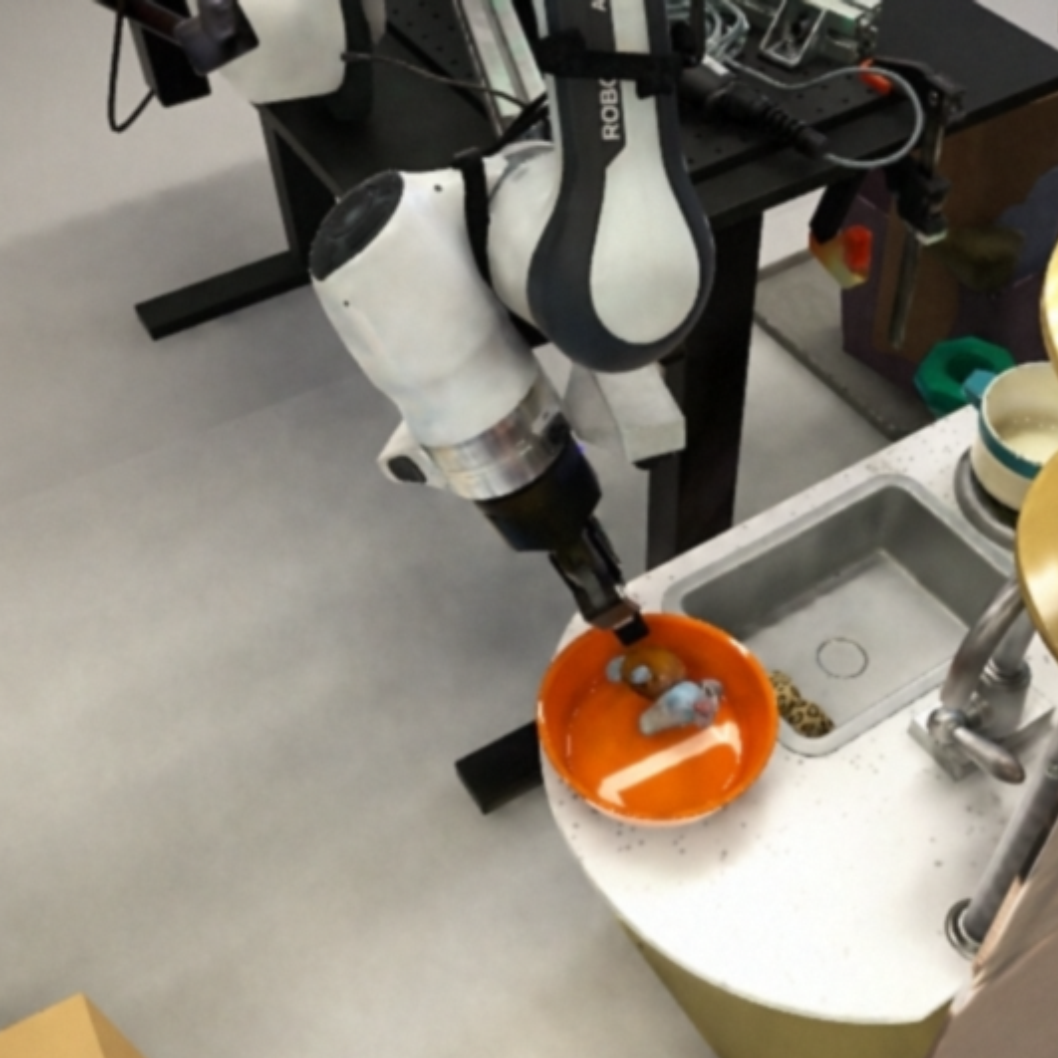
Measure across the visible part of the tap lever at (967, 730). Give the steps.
Physical span ≈ 6.6 cm
Endpoints: (934, 709), (1019, 763)
Apparent span = √((1019 - 934)² + (763 - 709)²) = 101 px
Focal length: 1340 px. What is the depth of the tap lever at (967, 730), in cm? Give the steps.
Depth = focal length · physical span / apparent span = 1340 · 6.6 / 101 = 87.6 cm
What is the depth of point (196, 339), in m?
2.072
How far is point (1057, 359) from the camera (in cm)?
55.1
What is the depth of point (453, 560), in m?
1.792
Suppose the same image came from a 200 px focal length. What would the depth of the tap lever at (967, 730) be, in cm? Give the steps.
Depth = focal length · physical span / apparent span = 200 · 6.6 / 101 = 13.1 cm
